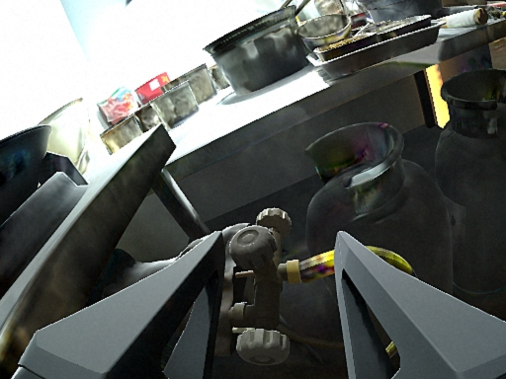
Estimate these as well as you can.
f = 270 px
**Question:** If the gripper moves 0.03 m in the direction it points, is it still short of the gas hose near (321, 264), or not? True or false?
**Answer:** true

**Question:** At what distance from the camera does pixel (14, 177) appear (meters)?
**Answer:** 0.174 m

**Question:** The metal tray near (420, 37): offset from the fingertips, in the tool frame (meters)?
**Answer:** right: 0.230 m, up: 0.100 m and forward: 0.344 m

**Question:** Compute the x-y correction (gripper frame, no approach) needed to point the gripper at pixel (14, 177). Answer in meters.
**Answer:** left: 0.251 m and down: 0.014 m

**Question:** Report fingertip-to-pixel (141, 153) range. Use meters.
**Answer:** 0.265 m

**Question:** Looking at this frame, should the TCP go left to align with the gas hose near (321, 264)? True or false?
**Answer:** false

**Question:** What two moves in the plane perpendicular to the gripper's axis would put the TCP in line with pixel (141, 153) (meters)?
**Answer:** left: 0.166 m and down: 0.045 m

